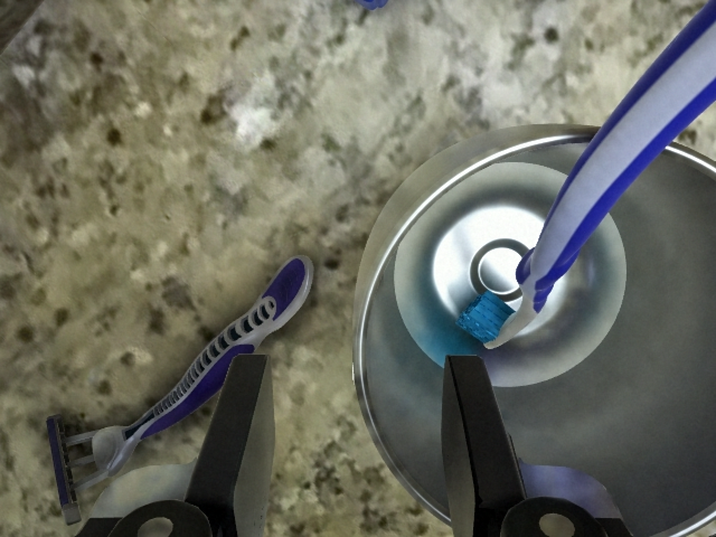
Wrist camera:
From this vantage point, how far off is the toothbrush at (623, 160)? Roughly 3.4 inches.
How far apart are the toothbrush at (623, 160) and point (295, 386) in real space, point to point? Just about 6.6 inches.
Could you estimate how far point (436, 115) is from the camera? That's 8.3 inches.
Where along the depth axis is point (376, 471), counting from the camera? The camera is 9.1 inches from point (376, 471).
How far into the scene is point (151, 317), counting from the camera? Point (151, 317) sits about 9.1 inches away.
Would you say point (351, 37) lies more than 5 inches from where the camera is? yes
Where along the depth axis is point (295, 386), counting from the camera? Its depth is about 9.1 inches.
